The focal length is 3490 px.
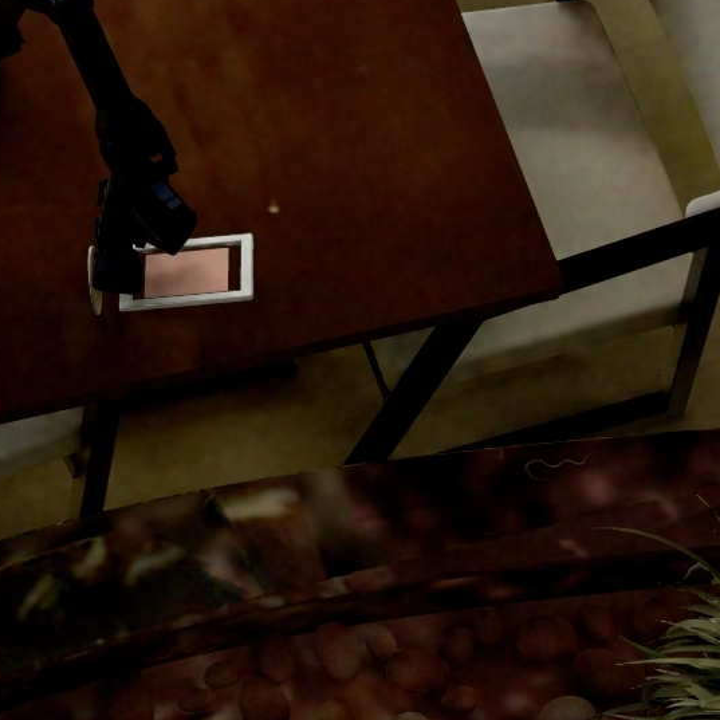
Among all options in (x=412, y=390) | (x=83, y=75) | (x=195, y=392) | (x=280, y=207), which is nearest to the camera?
(x=83, y=75)

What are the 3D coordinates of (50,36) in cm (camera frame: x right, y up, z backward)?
(-41.8, 43.6, -470.7)

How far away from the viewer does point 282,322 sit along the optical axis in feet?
15.09

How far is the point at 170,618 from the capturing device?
4.99 meters

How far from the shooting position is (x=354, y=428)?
5.40 meters

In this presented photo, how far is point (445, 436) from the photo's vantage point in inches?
213.64

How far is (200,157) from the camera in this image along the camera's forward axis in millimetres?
4677

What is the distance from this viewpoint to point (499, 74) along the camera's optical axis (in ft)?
17.22

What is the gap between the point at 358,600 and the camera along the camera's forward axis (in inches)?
200.98

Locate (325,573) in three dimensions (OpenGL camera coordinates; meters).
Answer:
(-0.051, -0.310, -5.067)

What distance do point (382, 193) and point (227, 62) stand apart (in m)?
0.28

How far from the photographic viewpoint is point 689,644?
15.890ft

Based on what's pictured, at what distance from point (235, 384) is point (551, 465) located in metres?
0.52

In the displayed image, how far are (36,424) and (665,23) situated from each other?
3.654ft

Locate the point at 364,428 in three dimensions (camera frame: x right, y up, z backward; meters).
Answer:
(0.006, -0.106, -5.403)

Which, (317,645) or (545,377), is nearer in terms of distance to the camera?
(317,645)

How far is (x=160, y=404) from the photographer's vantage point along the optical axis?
5.34 meters

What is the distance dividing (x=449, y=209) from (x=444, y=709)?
85.2 centimetres

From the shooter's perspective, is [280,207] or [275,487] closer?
[280,207]

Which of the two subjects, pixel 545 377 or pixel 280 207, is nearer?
pixel 280 207

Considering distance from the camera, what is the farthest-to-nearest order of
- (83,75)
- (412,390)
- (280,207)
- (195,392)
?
(195,392), (412,390), (280,207), (83,75)

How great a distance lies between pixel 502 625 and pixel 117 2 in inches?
45.03

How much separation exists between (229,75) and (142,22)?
0.14 metres
